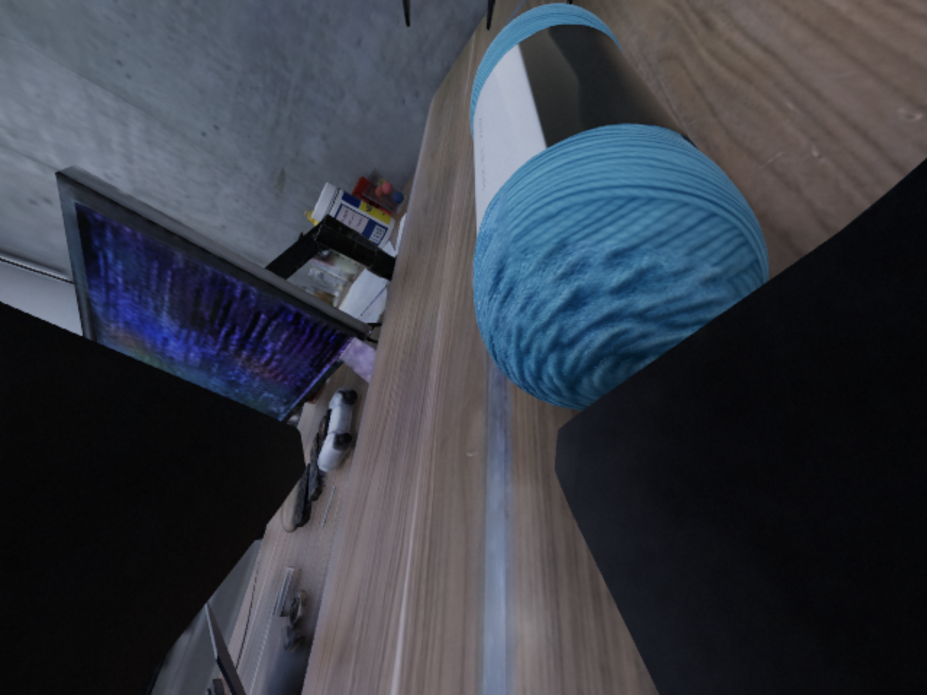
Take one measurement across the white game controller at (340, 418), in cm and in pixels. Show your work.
Real span ≈ 16.1 cm
Opposite edges: (331, 470), (346, 386)
Span in pixels = √((346 - 331)² + (470 - 386)²) = 85 px
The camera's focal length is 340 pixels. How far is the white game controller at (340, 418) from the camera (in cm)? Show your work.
Distance = focal length · real span / span in pixels = 340 · 16.1 / 85 = 64.4 cm
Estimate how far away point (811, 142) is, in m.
0.143
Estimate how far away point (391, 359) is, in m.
0.440
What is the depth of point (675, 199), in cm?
9.4
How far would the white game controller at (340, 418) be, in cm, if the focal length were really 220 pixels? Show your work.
Distance = focal length · real span / span in pixels = 220 · 16.1 / 85 = 41.7 cm
